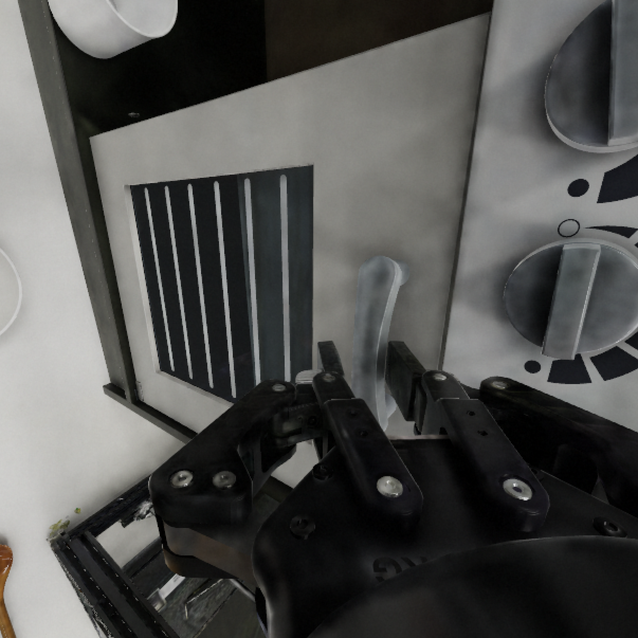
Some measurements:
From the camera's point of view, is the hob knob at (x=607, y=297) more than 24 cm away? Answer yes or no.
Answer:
No.
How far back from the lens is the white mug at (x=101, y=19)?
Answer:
Depth: 27.1 cm.
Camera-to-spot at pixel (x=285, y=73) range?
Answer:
It's about 48.8 cm away.
